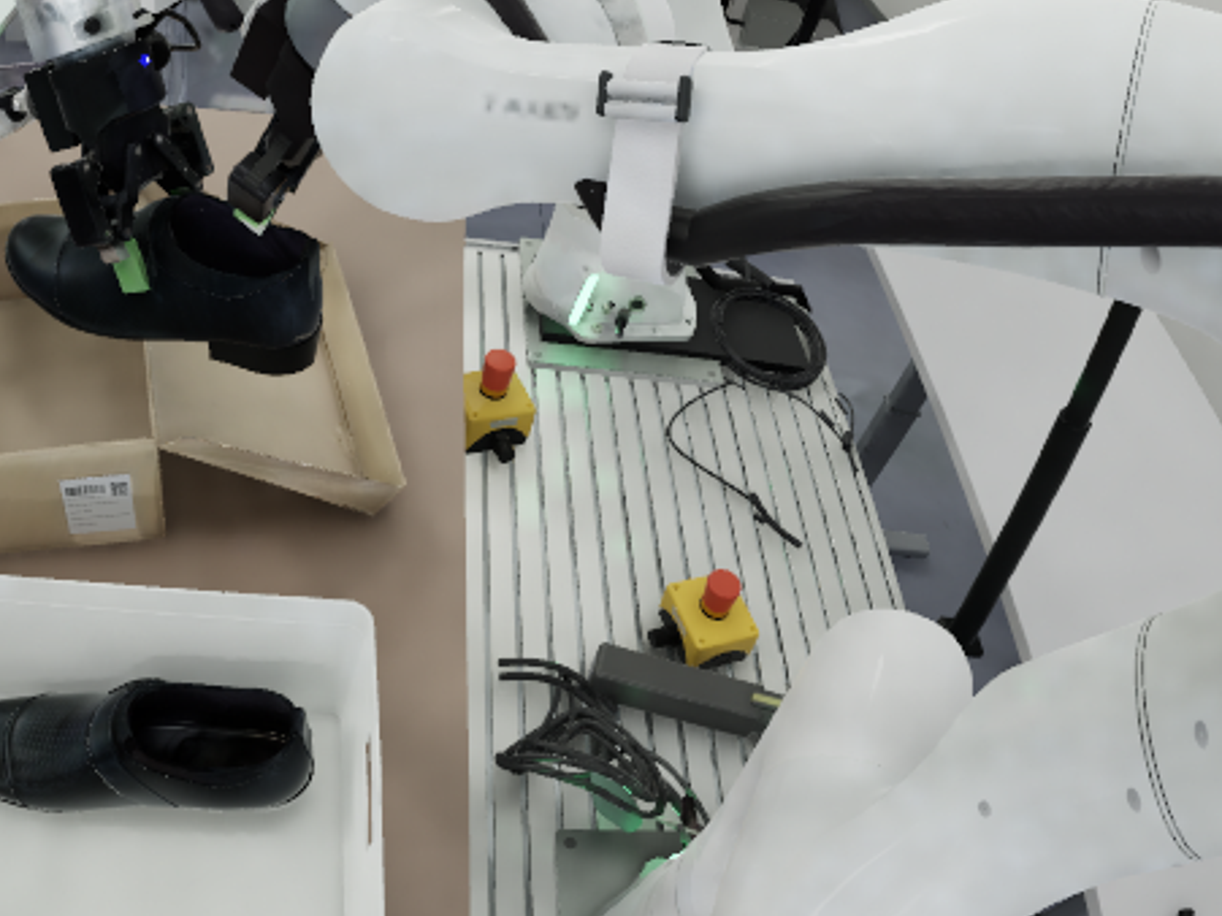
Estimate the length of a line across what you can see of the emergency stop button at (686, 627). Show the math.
True span ≈ 10.0 cm
Edge pixels: (647, 639), (747, 610)
Apparent span = √((747 - 647)² + (639 - 610)²) = 104 px
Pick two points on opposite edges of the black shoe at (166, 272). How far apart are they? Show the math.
True span ≈ 10.9 cm
Edge pixels: (151, 340), (186, 192)
Apparent span = √((186 - 151)² + (340 - 192)²) = 152 px
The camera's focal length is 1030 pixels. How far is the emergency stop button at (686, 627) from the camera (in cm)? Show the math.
Distance from the camera = focal length × true span / apparent span = 1030 × 10.0 / 104 = 99.0 cm
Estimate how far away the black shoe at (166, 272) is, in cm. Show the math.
Distance from the camera = focal length × true span / apparent span = 1030 × 10.9 / 152 = 73.9 cm
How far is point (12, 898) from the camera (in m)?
0.61
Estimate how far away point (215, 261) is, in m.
0.75
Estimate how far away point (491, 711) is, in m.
0.92
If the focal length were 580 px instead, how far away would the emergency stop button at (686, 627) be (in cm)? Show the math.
Distance from the camera = focal length × true span / apparent span = 580 × 10.0 / 104 = 55.8 cm
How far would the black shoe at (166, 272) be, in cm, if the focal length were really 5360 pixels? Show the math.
Distance from the camera = focal length × true span / apparent span = 5360 × 10.9 / 152 = 384.4 cm
